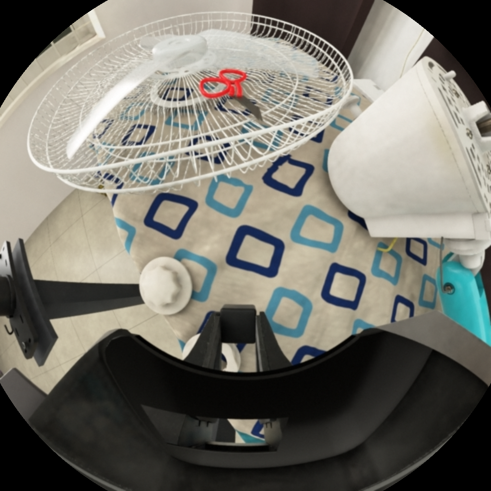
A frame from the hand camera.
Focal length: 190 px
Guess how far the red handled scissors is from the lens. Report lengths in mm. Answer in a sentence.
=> It's roughly 155 millimetres from the lens.
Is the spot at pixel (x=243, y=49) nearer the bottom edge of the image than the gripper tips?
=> No.
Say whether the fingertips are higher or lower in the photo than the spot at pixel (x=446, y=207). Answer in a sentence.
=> The fingertips are lower in the photo.
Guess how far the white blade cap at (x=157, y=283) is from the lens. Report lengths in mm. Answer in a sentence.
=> It's roughly 159 millimetres from the lens.
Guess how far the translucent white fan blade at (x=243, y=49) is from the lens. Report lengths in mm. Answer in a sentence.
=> It's roughly 169 millimetres from the lens.
